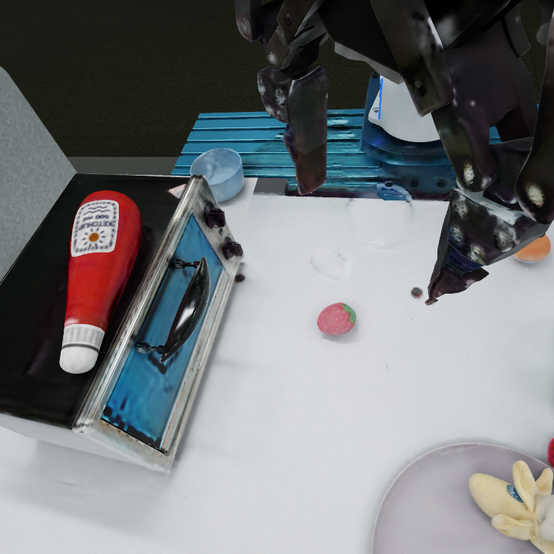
I'd like to know the distance between the banana at (544,520) and the pink strawberry at (343,316). Measure in centimeters. -> about 32.6 centimeters
For this image, determine the depth of the red ketchup bottle at (102,277). Measure in centimeters. -> about 47.5 centimeters
What's the depth of the banana at (544,520) in this frame in centimeters? -> about 45.0 centimeters
